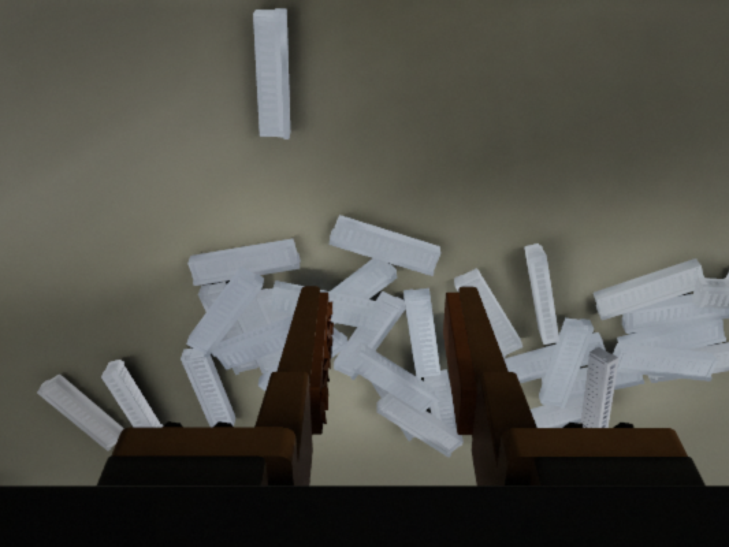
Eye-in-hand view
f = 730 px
Operator: What's the distance from my viewpoint to the point at (721, 364)?
A) 13 centimetres
B) 23 centimetres
C) 7 centimetres
Robot: B)
Operator: For my depth test, please say which of the point at (134, 488) and the point at (717, 356) is the farther object.
A) the point at (134, 488)
B) the point at (717, 356)
Robot: B)
Operator: Is the point at (7, 267) set back farther from the camera than the point at (272, 383)?
A) No
B) Yes
Robot: B)
Operator: More than 4 centimetres between the camera and the point at (639, 509)?
A) No
B) Yes
Robot: B)
Operator: quick q: the point at (651, 6) under 20 centimetres from the cam?
A) Yes
B) No
Robot: A)
Operator: What's the spatial distance between the point at (272, 383) and the point at (721, 364)?
A) 9 centimetres
B) 16 centimetres
Robot: B)
